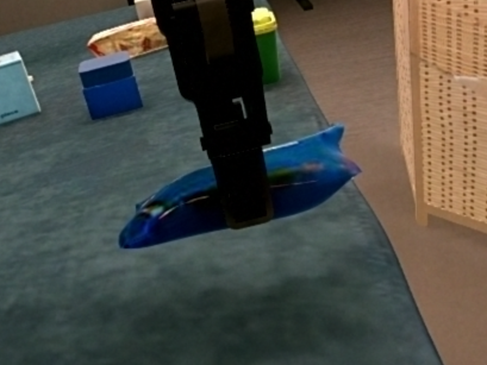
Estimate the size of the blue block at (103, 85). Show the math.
Actual span: about 6.0 cm
Edges: (83, 91), (135, 78)
Span in the image = sqrt((135 - 83)^2 + (91 - 78)^2) = 54 px
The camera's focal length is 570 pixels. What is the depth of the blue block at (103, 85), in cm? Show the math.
Depth = focal length * actual span / span in the image = 570 * 6.0 / 54 = 63.3 cm
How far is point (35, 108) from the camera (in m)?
0.74
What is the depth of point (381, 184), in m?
1.88
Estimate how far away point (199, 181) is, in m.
0.27
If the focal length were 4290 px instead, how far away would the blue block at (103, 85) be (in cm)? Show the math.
Depth = focal length * actual span / span in the image = 4290 * 6.0 / 54 = 476.7 cm
